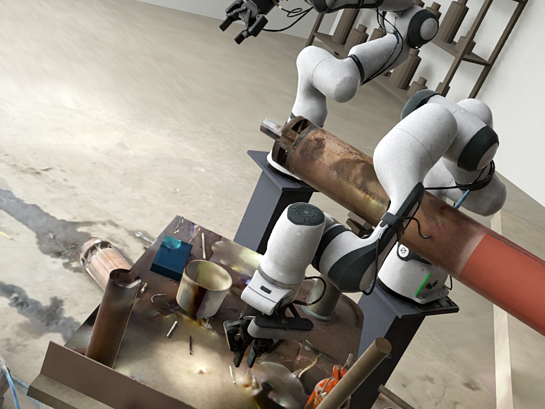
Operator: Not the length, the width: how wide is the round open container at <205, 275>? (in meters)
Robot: 0.10
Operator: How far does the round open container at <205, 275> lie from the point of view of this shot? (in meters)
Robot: 1.63
